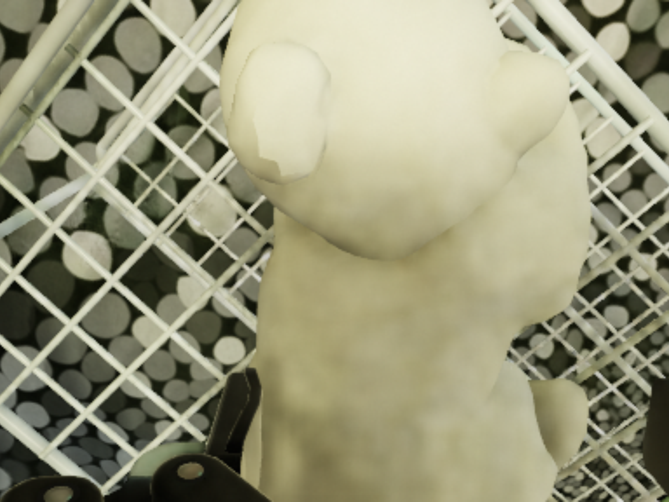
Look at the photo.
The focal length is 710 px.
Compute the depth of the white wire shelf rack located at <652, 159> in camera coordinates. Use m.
0.40 meters

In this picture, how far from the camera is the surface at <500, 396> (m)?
0.19 meters

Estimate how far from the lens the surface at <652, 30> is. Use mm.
524 millimeters

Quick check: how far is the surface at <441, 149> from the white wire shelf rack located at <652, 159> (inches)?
12 inches

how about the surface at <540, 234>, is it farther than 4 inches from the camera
Yes

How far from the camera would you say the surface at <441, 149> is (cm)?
15 centimeters

